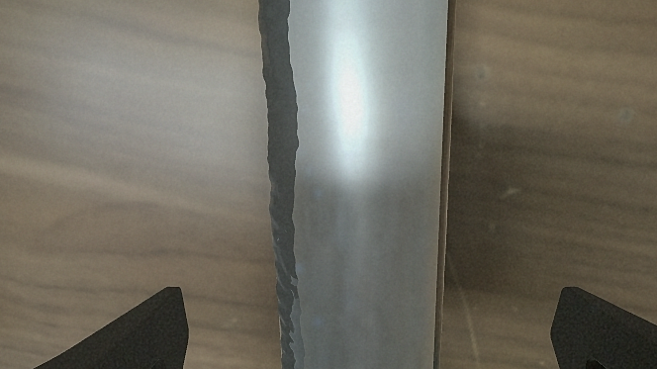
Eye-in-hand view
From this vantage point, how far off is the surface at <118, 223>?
around 15.9 cm
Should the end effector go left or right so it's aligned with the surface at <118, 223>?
left
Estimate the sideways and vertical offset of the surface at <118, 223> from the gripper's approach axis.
left: 7.6 cm and down: 1.1 cm
